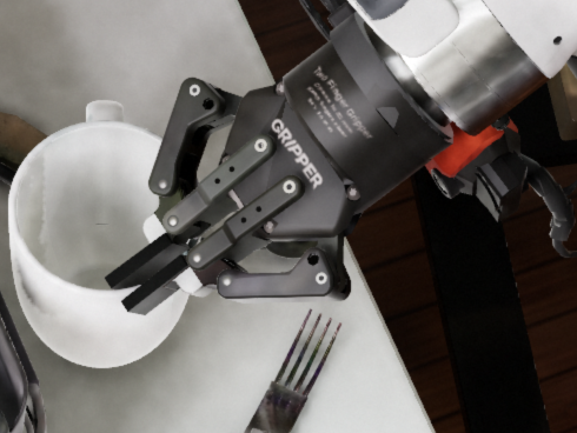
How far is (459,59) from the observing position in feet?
3.657

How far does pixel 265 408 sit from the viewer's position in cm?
133.4

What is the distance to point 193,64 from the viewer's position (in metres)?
1.429

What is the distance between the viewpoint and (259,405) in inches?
52.55

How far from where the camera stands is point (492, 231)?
89.62 inches

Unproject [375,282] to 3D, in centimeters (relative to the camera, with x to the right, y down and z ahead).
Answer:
(8.4, 6.4, 237.2)

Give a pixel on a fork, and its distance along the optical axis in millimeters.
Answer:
[280, 415], 1333 millimeters

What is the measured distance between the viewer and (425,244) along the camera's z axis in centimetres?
229.1

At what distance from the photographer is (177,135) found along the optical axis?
1.184m

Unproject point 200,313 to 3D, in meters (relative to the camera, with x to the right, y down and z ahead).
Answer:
(-0.048, 0.054, 1.361)

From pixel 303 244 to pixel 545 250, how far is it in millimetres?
1059

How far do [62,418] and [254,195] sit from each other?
22.6 centimetres

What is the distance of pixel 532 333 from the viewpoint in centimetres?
236.0

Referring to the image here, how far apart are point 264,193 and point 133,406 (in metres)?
0.220
